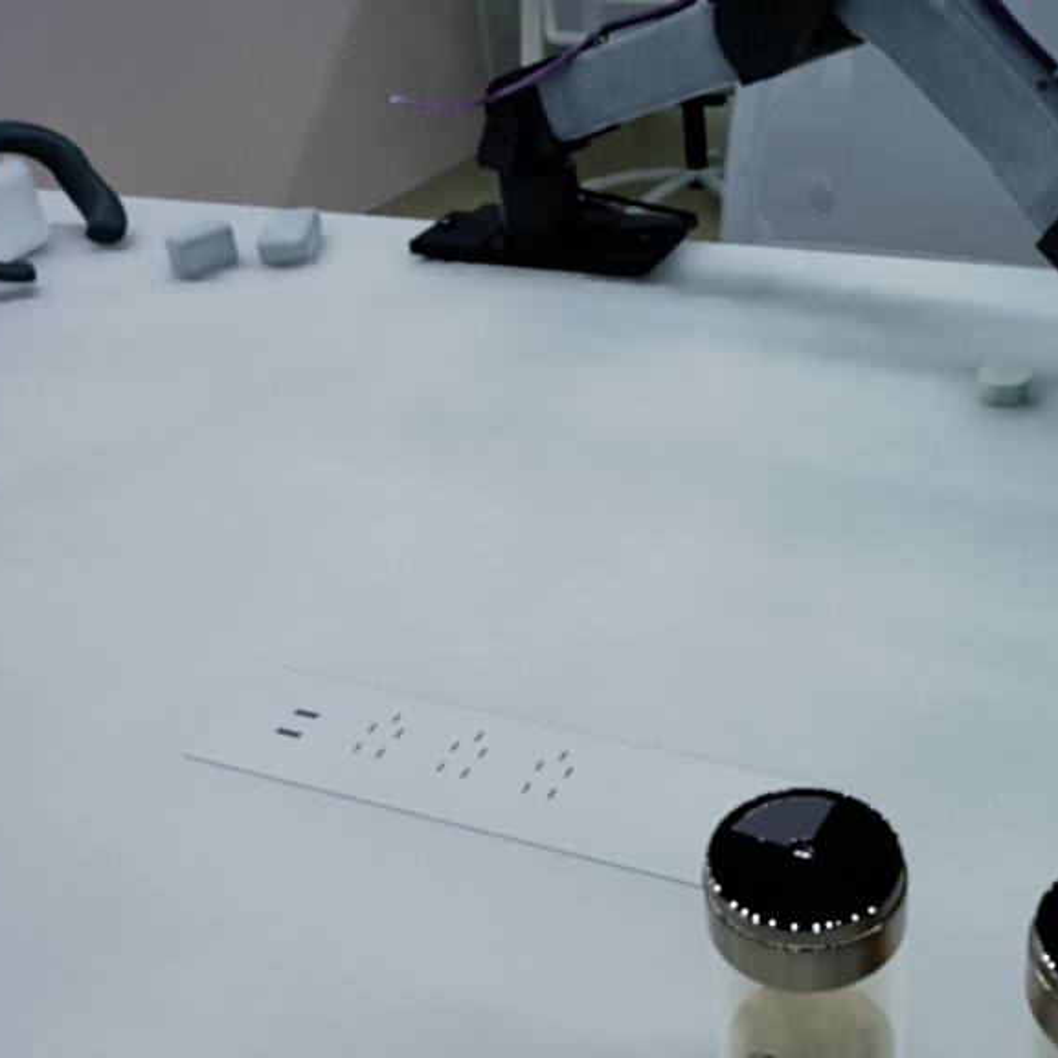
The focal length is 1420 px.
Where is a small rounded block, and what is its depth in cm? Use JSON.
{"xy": [219, 245], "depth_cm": 114.7}
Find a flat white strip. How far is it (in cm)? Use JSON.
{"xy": [449, 779], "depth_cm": 60.8}
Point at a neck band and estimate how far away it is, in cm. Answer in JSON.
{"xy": [6, 202], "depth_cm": 118.7}
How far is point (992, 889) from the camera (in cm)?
53.5
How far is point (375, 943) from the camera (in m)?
0.535
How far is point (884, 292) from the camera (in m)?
1.017
